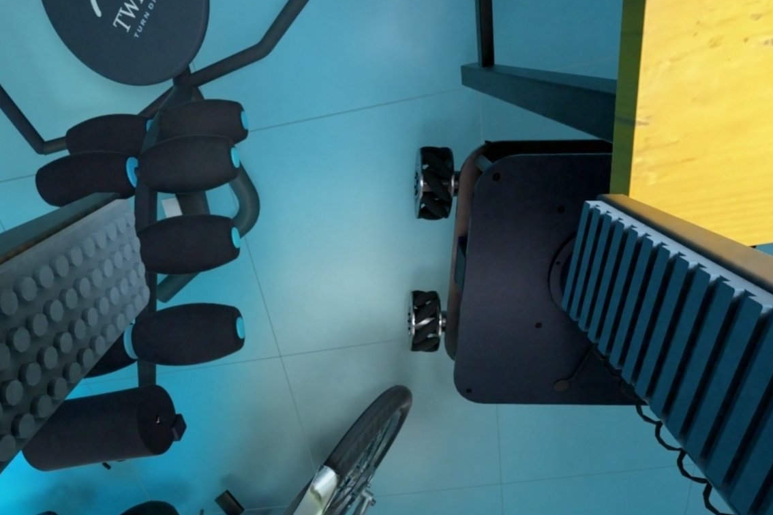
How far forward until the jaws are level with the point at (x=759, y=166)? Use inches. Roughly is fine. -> 7 inches
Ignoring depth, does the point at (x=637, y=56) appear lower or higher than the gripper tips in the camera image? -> higher
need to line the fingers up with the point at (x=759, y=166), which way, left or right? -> right
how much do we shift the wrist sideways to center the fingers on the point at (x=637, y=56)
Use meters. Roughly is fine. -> 0.14 meters right
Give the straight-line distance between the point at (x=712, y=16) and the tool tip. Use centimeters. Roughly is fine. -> 25 centimeters
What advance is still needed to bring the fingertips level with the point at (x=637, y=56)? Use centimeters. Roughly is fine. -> 18 centimeters
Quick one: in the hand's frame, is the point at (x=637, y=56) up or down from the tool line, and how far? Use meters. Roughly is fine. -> 0.04 meters up
